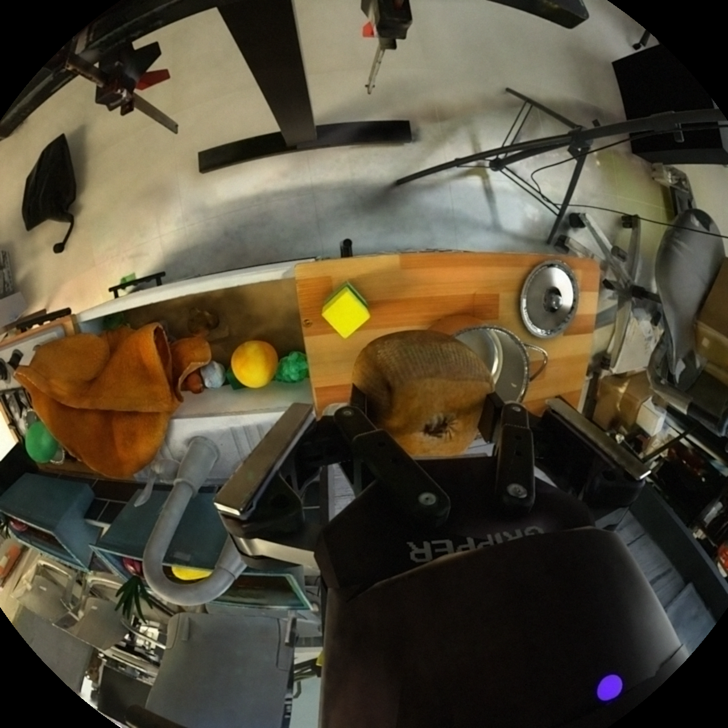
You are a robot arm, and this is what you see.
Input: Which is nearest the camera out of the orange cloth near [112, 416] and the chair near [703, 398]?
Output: the orange cloth
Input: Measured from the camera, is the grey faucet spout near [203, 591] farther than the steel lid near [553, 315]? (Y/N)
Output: N
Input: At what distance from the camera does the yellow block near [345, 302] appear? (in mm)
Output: 243 mm
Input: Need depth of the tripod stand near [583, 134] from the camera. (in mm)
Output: 353 mm
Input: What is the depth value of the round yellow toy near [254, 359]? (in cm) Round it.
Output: 35 cm
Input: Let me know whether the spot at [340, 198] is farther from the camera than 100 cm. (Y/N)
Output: N
